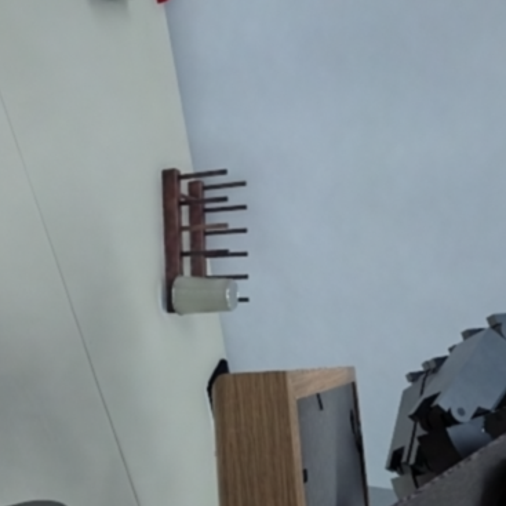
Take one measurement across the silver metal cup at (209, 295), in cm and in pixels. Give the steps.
Actual span ~ 9.5 cm
Edge pixels: (172, 295), (238, 295)
Span in the image = 238 - 172 = 66 px
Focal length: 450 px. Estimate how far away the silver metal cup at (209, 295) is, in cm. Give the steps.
Depth = focal length * actual span / span in the image = 450 * 9.5 / 66 = 64.8 cm
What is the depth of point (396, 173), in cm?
69.1
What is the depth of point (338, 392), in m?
0.225
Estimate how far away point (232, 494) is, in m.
0.136
